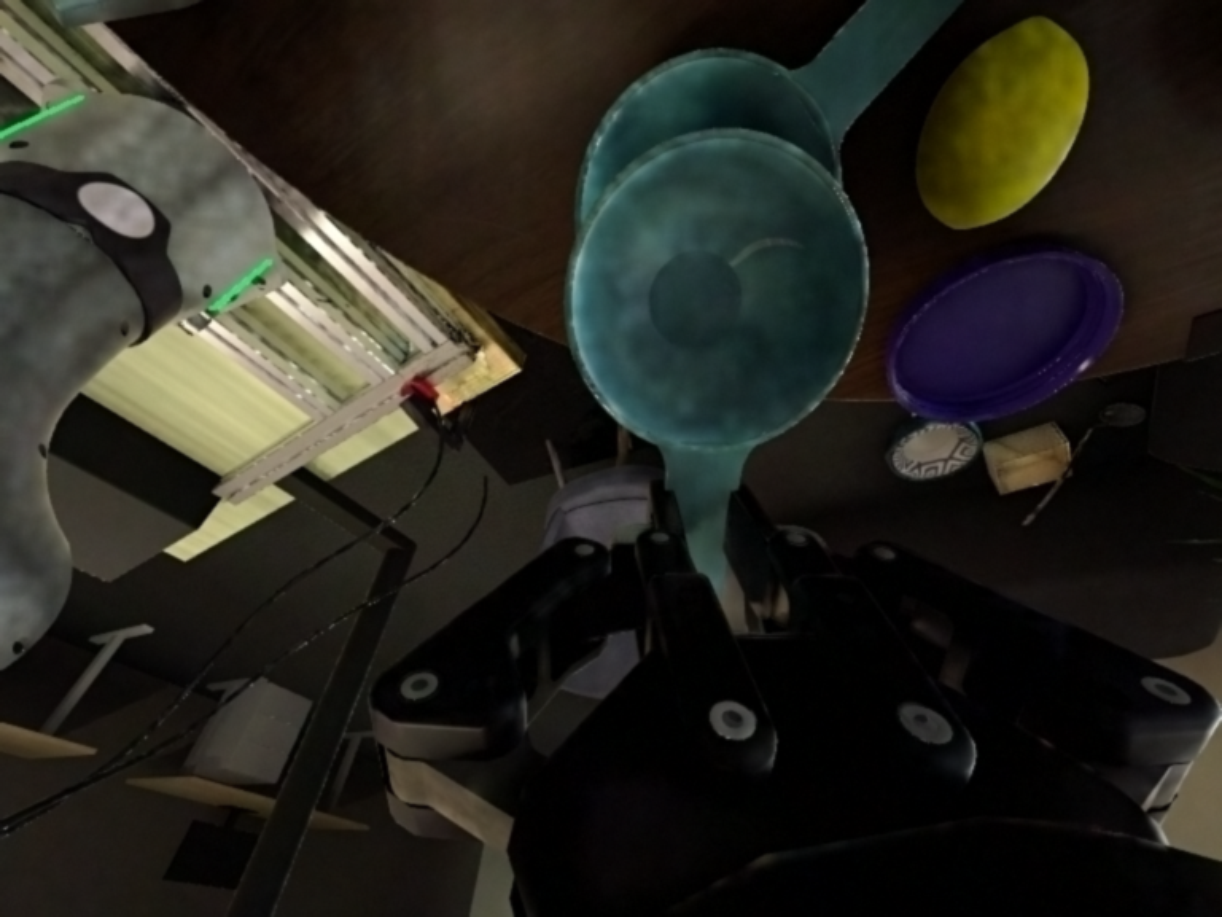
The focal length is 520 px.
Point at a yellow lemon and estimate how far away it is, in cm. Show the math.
Position in the image: (1035, 77)
Edges: (945, 82), (1058, 167)
Apparent span = sqrt((1058 - 945)**2 + (167 - 82)**2) = 141 px
Physical span ~ 4.6 cm
Distance = focal length * physical span / apparent span = 520 * 4.6 / 141 = 17.0 cm
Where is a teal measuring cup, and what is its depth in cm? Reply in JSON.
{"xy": [704, 266], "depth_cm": 16.7}
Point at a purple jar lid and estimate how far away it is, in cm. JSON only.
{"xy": [1001, 360], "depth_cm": 26.8}
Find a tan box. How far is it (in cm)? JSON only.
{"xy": [1044, 448], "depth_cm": 109.4}
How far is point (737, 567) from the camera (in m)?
0.150
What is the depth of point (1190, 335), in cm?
25.1
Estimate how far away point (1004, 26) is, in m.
0.179
